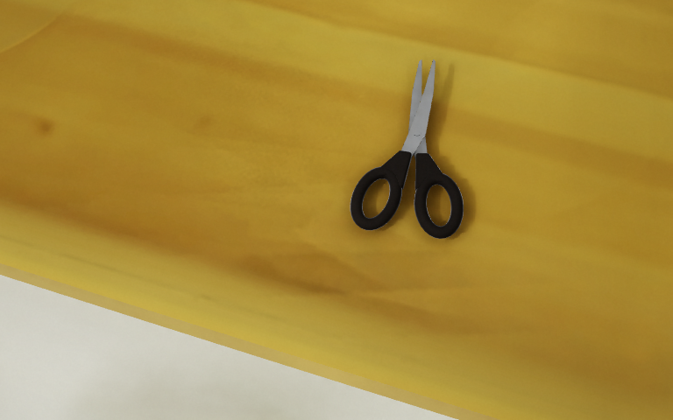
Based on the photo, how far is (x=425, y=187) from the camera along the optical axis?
523 millimetres

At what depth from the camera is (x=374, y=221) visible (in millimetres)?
515

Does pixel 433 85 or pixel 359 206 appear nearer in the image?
pixel 359 206

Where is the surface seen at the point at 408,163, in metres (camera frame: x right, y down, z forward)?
(0.044, -0.029, 0.532)

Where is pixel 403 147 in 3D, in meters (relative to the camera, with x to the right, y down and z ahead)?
(0.041, -0.039, 0.538)

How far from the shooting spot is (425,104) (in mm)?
551

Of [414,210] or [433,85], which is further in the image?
[433,85]

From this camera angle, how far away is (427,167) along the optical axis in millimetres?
529

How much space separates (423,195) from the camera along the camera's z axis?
521 mm

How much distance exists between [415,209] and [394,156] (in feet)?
0.124

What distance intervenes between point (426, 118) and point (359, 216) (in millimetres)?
80

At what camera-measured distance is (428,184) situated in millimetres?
524

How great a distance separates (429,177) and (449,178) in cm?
1.2

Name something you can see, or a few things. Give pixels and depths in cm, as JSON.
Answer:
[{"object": "black handled scissors", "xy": [400, 164], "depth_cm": 53.1}]

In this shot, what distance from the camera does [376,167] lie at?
1.747 ft

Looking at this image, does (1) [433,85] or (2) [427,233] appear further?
(1) [433,85]

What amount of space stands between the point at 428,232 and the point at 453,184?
0.034 meters

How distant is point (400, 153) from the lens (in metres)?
0.534
